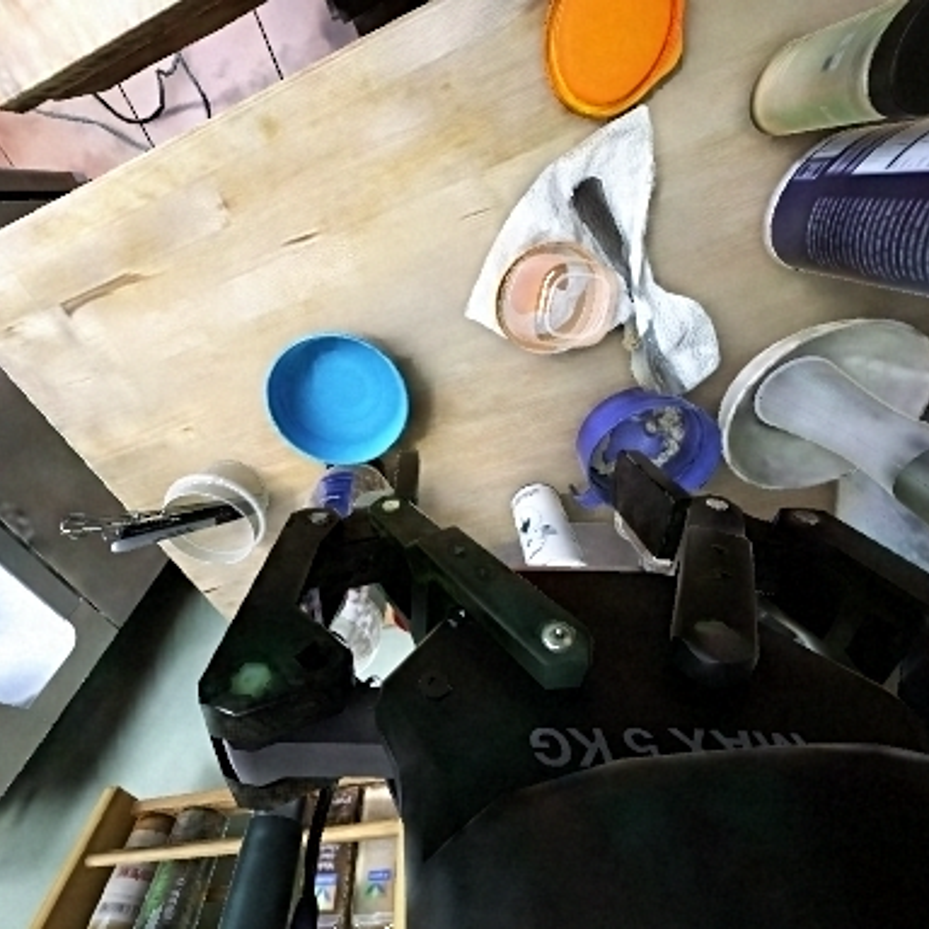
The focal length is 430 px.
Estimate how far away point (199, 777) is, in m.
0.501
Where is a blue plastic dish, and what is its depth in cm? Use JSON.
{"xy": [320, 388], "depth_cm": 38.7}
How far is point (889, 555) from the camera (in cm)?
9.4
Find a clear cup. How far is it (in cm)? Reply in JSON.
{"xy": [560, 301], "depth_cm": 26.5}
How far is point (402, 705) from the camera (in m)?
0.067
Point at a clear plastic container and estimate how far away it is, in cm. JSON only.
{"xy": [231, 477], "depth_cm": 40.5}
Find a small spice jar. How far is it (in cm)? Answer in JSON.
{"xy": [797, 81], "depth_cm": 23.8}
